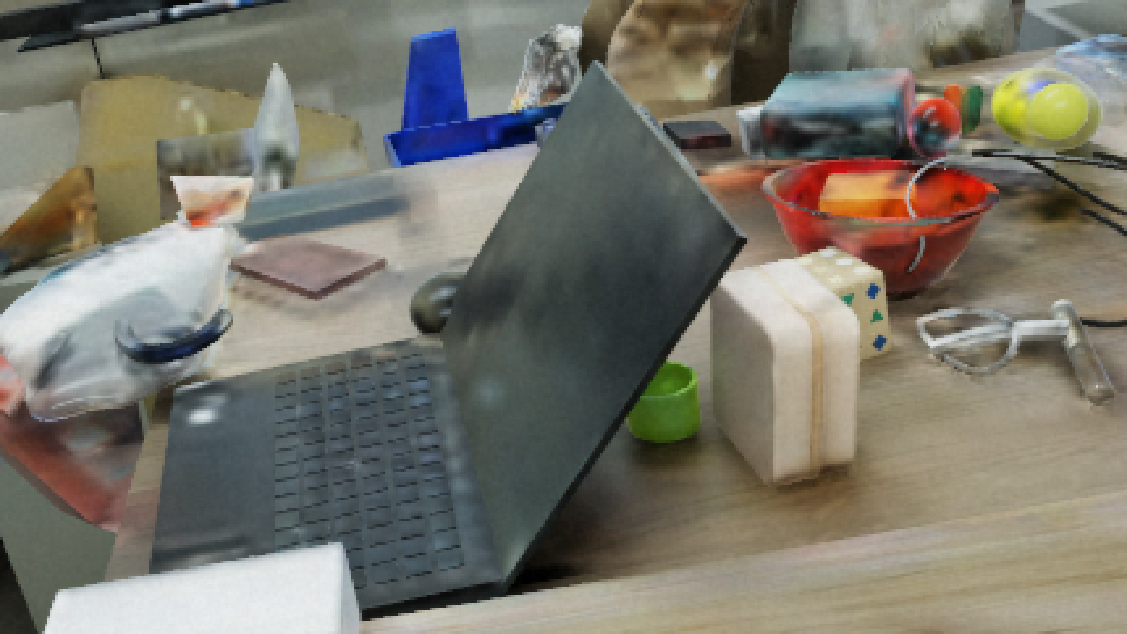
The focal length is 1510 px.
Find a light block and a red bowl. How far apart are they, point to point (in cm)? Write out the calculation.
Light block: pixel (764, 360), depth ~ 80.5 cm
Red bowl: pixel (905, 244), depth ~ 95.6 cm
Offset in the image plane ~ 14.5 cm
Depth offset = 95.6 - 80.5 = 15.1 cm
Straight-line distance = sqrt(offset in the image plane**2 + depth offset**2) = sqrt(14.5**2 + 15.1**2) = 20.9 cm
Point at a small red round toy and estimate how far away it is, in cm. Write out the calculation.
Position in the image: (955, 119)
Edge pixels: (912, 148), (980, 86)
Apparent span = sqrt((980 - 912)**2 + (148 - 86)**2) = 92 px
True span ~ 7.1 cm
Depth = focal length * true span / apparent span = 1510 * 7.1 / 92 = 116.5 cm
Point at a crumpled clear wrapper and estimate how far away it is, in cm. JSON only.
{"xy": [1125, 116], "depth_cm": 112.7}
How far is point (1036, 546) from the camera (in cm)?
67.9
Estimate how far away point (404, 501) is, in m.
0.862
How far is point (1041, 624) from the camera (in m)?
0.631
